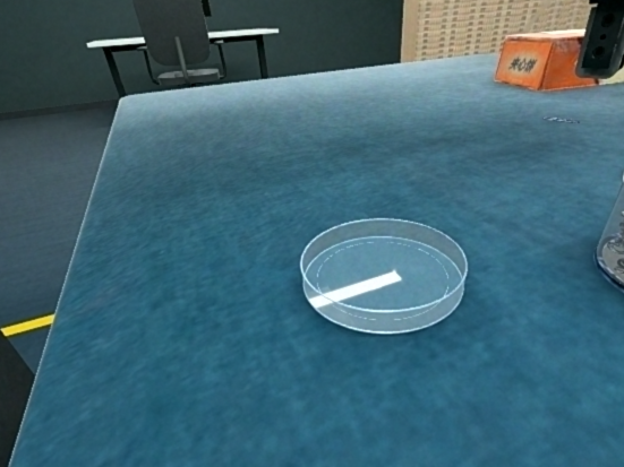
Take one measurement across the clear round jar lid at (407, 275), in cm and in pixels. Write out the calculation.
True size ~ 6.1 cm
Endpoints: (302, 275), (465, 275)
Size in the image = 465 - 302 = 163 px
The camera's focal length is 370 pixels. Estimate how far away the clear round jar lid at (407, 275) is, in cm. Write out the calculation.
Distance = focal length * true size / size in the image = 370 * 6.1 / 163 = 13.8 cm
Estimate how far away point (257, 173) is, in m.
0.25
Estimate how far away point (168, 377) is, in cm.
10.8
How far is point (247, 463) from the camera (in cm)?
8.6
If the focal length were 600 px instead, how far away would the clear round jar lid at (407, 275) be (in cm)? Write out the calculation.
Distance = focal length * true size / size in the image = 600 * 6.1 / 163 = 22.5 cm
